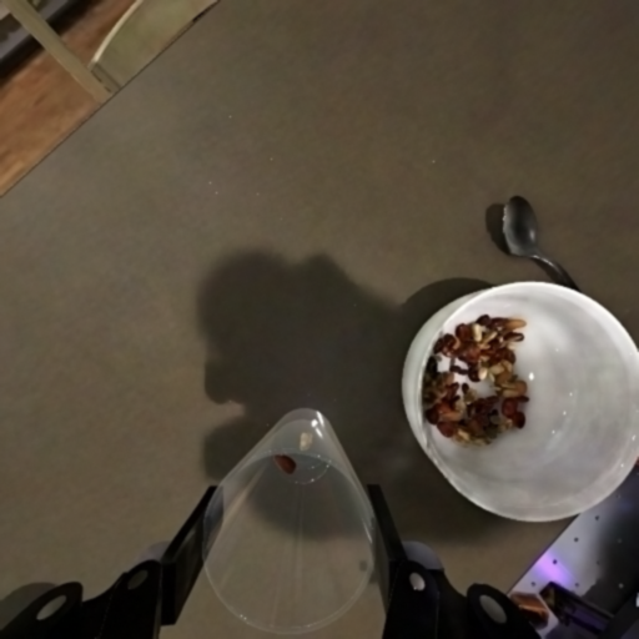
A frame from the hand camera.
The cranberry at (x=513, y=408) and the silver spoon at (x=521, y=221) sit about 0.18 m from each other.
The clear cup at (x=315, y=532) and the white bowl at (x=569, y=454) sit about 0.21 m from each other.
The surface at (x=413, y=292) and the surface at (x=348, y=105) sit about 0.21 m from each other.
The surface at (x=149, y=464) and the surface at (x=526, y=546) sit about 0.39 m from each other.
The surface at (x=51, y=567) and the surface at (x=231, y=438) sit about 0.21 m from each other.
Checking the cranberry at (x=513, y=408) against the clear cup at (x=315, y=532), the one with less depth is the clear cup.
